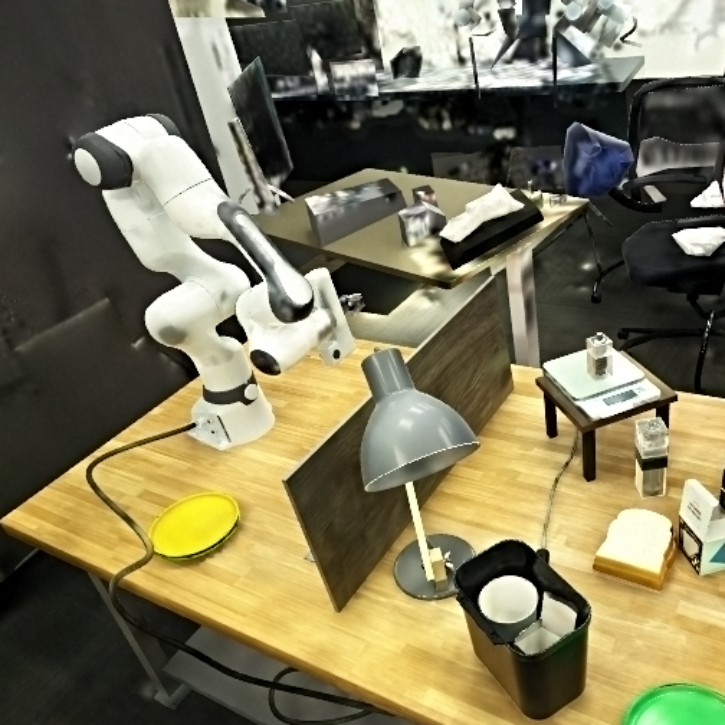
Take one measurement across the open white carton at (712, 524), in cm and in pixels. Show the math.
Real size ≈ 12.7 cm
Edge pixels: (708, 573), (715, 495)
Size in the image = √((715 - 708)² + (573 - 495)²) = 78 px
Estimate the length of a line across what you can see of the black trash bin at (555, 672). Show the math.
Real size ≈ 23.6 cm
Edge pixels: (474, 556), (582, 691)
Size in the image = √((582 - 474)² + (691 - 556)²) = 173 px
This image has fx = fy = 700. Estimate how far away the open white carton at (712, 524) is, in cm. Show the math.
Depth = focal length · real size / size in the image = 700 · 12.7 / 78 = 114.0 cm
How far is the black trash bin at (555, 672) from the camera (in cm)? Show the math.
Depth = focal length · real size / size in the image = 700 · 23.6 / 173 = 95.5 cm
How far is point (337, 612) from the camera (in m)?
1.190
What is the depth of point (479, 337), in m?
1.500
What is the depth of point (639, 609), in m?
1.111
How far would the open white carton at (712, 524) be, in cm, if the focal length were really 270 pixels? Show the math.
Depth = focal length · real size / size in the image = 270 · 12.7 / 78 = 44.0 cm
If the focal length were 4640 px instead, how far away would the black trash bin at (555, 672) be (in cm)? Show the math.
Depth = focal length · real size / size in the image = 4640 · 23.6 / 173 = 633.0 cm
